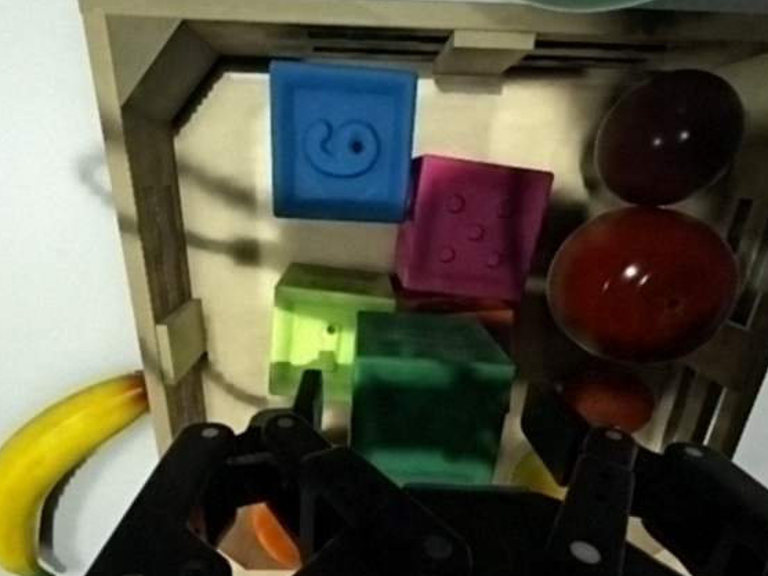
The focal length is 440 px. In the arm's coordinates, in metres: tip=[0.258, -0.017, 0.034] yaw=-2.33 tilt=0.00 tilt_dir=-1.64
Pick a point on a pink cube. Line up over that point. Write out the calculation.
Pink cube: at (492, 241)
Going straight down, the gripper lands at: (413, 362)
Error right in the picture ≈ 0.030 m
Error up in the picture ≈ 0.054 m
Picture right, in the arm's axes = (cos(yaw), sin(yaw)) = (cos(-2.33), sin(-2.33)) = (-0.688, -0.725)
Picture up, in the arm's axes = (-sin(yaw), cos(yaw)) = (0.725, -0.688)
Move = error right × picture right + error up × picture up = 0.030 × (-0.688, -0.725) + 0.054 × (0.725, -0.688) = (0.019, -0.059) m
New position = tip + move = (0.258, -0.017) + (0.019, -0.059) = (0.277, -0.076) m
Length of the move = √(0.019² + (-0.059)²) = 0.062 m
Lined up already (within 0.02 m)? 0.062 ≥ 0.02, so no
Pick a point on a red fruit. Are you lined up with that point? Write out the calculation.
Red fruit: at (620, 256)
Going straight down, the gripper lands at: (413, 362)
Error right in the picture ≈ 0.083 m
Error up in the picture ≈ 0.052 m
Picture right, in the arm's axes = (cos(yaw), sin(yaw)) = (cos(-2.33), sin(-2.33)) = (-0.688, -0.725)
Picture up, in the arm's axes = (-sin(yaw), cos(yaw)) = (0.725, -0.688)
Move = error right × picture right + error up × picture up = 0.083 × (-0.688, -0.725) + 0.052 × (0.725, -0.688) = (-0.019, -0.096) m
New position = tip + move = (0.258, -0.017) + (-0.019, -0.096) = (0.239, -0.113) m
Length of the move = √((-0.019)² + (-0.096)²) = 0.098 m
Lined up (within 0.02 m)? 0.098 ≥ 0.02, so no
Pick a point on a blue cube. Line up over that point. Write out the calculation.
Blue cube: at (314, 129)
Going straight down, the gripper lands at: (413, 362)
Error right in the picture ≈ -0.047 m
Error up in the picture ≈ 0.092 m
Picture right, in the arm's axes = (cos(yaw), sin(yaw)) = (cos(-2.33), sin(-2.33)) = (-0.688, -0.725)
Picture up, in the arm's axes = (-sin(yaw), cos(yaw)) = (0.725, -0.688)
Move = error right × picture right + error up × picture up = -0.047 × (-0.688, -0.725) + 0.092 × (0.725, -0.688) = (0.099, -0.029) m
New position = tip + move = (0.258, -0.017) + (0.099, -0.029) = (0.357, -0.046) m
Length of the move = √(0.099² + (-0.029)²) = 0.103 m
Lined up already (within 0.02 m)? 0.103 ≥ 0.02, so no
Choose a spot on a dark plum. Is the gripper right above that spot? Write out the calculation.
Dark plum: at (699, 130)
Going straight down, the gripper lands at: (413, 362)
Error right in the picture ≈ 0.103 m
Error up in the picture ≈ 0.102 m
Picture right, in the arm's axes = (cos(yaw), sin(yaw)) = (cos(-2.33), sin(-2.33)) = (-0.688, -0.725)
Picture up, in the arm's axes = (-sin(yaw), cos(yaw)) = (0.725, -0.688)
Move = error right × picture right + error up × picture up = 0.103 × (-0.688, -0.725) + 0.102 × (0.725, -0.688) = (0.003, -0.145) m
New position = tip + move = (0.258, -0.017) + (0.003, -0.145) = (0.261, -0.162) m
Length of the move = √(0.003² + (-0.145)²) = 0.145 m
Lined up (within 0.02 m)? 0.145 ≥ 0.02, so no
